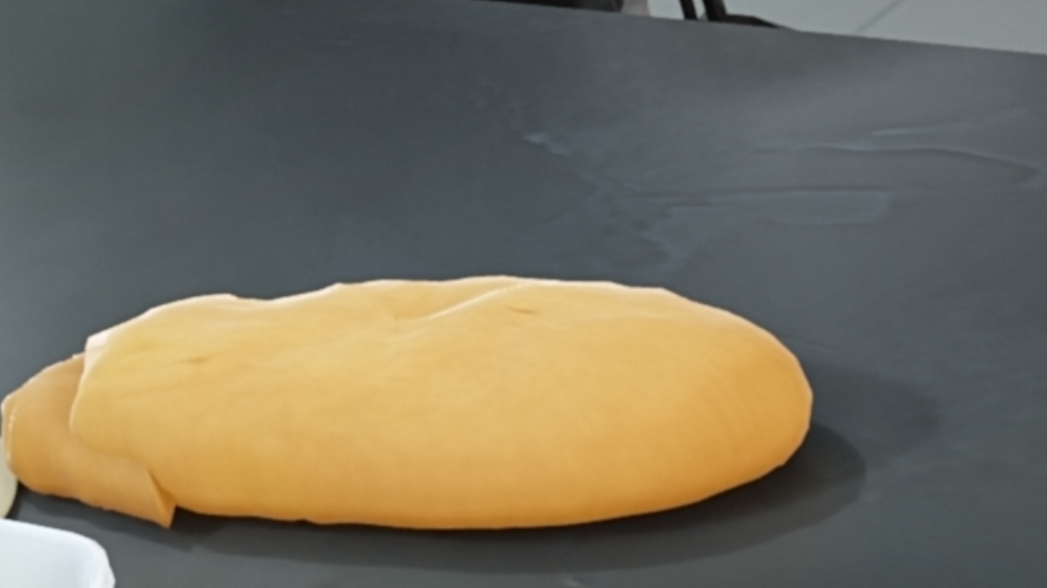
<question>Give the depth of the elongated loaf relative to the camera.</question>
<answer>Looks like 0.78 metres.</answer>
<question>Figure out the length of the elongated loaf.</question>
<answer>Around 0.16 metres long.</answer>
